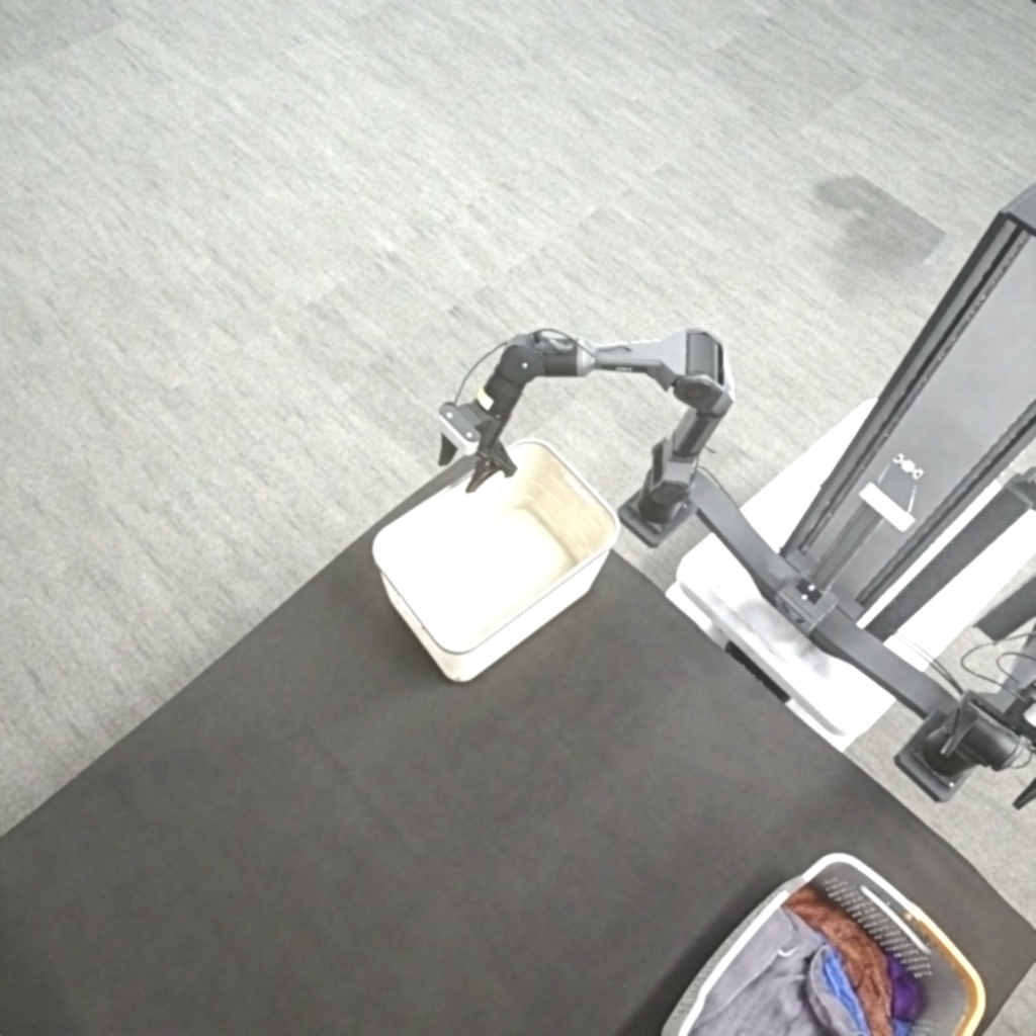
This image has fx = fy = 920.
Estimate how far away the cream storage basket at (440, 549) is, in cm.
148.9
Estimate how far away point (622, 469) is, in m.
2.635
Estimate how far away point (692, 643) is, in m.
1.593
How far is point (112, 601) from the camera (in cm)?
232.6
